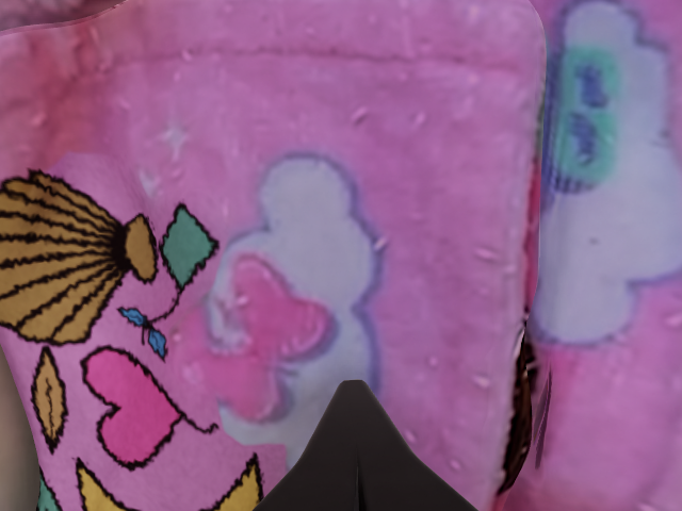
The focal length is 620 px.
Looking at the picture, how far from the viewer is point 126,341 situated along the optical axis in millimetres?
154

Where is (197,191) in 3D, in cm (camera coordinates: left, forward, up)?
(2.9, 12.8, 1.3)

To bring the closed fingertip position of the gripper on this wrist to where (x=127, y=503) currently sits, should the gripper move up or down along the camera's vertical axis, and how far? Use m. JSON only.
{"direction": "down", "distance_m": 0.030}

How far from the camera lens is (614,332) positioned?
114 mm

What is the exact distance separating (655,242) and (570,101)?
0.03m

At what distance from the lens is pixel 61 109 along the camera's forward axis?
0.14m

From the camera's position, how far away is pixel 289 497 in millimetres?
69

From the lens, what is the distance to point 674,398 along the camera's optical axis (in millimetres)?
107

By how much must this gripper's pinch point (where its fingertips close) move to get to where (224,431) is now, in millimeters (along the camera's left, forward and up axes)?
(27, 18, -10)

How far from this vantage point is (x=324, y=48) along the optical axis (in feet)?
0.39

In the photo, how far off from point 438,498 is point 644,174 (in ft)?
0.26

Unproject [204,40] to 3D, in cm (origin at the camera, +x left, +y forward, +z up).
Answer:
(2.8, 12.5, 4.3)

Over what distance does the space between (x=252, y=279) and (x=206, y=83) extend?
0.134 ft

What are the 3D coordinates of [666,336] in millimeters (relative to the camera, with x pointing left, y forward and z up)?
(-58, 109, -15)

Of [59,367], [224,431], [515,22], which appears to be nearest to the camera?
[515,22]

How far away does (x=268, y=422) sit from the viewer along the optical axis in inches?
5.07

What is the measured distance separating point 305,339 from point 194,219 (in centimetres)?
3.4

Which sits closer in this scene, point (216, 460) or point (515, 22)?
point (515, 22)

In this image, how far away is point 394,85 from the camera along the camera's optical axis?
117mm

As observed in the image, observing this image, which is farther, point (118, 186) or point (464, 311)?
point (118, 186)

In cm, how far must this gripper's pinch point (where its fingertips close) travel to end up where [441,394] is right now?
1.9

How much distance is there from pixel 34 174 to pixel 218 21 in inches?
2.14

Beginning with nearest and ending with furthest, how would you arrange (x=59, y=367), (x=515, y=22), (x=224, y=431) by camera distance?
(x=515, y=22) → (x=224, y=431) → (x=59, y=367)

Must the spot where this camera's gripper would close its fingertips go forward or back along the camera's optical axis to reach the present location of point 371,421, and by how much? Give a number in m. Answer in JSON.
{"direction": "back", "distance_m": 0.025}

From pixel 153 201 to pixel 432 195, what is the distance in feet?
0.21

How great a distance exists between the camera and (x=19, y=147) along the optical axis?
5.31 inches
